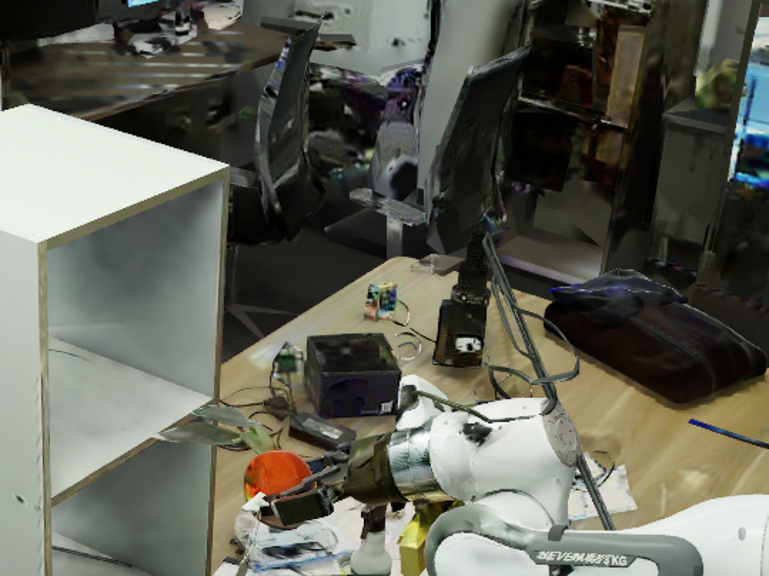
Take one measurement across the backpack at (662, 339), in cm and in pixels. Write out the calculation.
Actual size ≈ 47.6 cm
Opposite edges: (567, 286), (740, 383)
Size in pixels = sqrt((740 - 567)^2 + (383 - 286)^2) = 198 px
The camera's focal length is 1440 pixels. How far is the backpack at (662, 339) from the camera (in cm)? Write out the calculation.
Distance from the camera = focal length * actual size / size in pixels = 1440 * 47.6 / 198 = 346.2 cm
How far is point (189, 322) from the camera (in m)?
1.73
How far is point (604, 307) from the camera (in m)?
3.38
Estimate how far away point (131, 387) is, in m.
1.75
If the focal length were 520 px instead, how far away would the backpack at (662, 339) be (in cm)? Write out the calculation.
Distance from the camera = focal length * actual size / size in pixels = 520 * 47.6 / 198 = 125.0 cm
